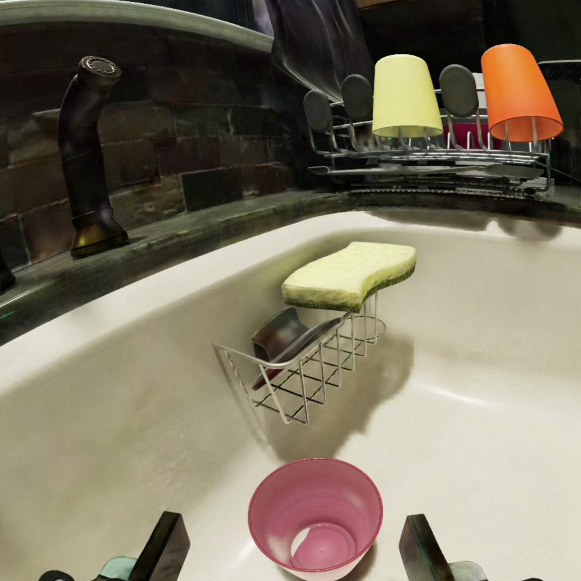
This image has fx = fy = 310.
### Given the pink cup at (299, 494) and the dish rack at (359, 110), return the one farther from the camera.
The dish rack is further away.

### I'd like to know which is nearer the camera: the yellow sponge at (351, 265) or the wire sink caddy at (337, 335).
That's the wire sink caddy.

### How far into the scene is the yellow cup at (397, 103), counting from the camera? (in inches)
It's about 9.7 in away.

### For this image, determine the depth of the orange cup at (506, 89). (in inches)
The camera is 7.0 in from the orange cup at (506, 89).

### Give me the depth of the faucet at (86, 195). (in inches)
Roughly 6.8 in.

